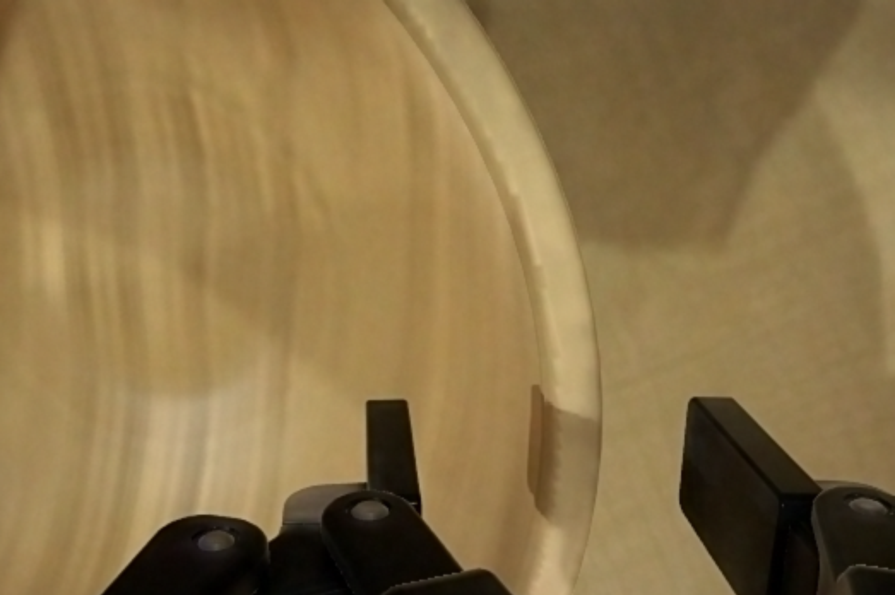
Operator: How far forward of the tool tip is the spot at (849, 453), along the tool axis? Use mm.
Robot: ~117 millimetres
Operator: What's the along-axis gap between the gripper tips and the spot at (67, 440)? Use mm.
Robot: ~148 millimetres
Operator: In the eye-in-hand camera, how far vertically is the spot at (849, 453) from the gripper's approach line? Use mm.
Robot: down by 58 millimetres
Operator: In the gripper frame, what is the left/right and up/down move toward the spot at (136, 532)? Use mm.
Robot: left by 106 millimetres and down by 95 millimetres
